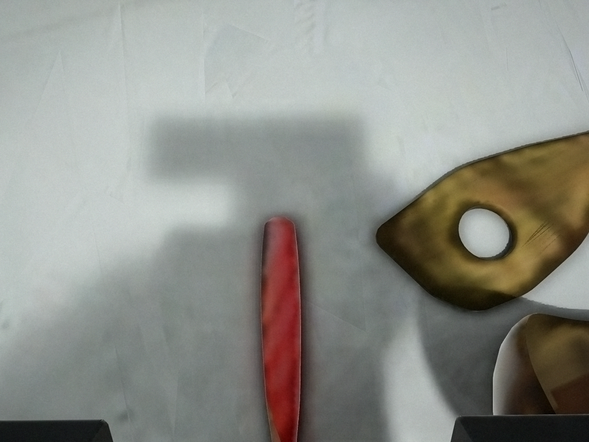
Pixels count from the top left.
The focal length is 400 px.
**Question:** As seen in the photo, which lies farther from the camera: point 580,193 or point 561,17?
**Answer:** Point 561,17 is more distant.

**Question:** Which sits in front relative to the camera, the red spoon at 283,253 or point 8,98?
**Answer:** Closer: the red spoon at 283,253

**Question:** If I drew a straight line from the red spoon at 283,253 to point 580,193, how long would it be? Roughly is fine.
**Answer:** Around 13 cm, point to point.

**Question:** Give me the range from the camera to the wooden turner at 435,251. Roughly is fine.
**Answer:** Close to 17 cm.

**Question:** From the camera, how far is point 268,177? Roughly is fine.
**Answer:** Depth: 19 cm.

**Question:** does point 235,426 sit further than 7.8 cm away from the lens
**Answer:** yep

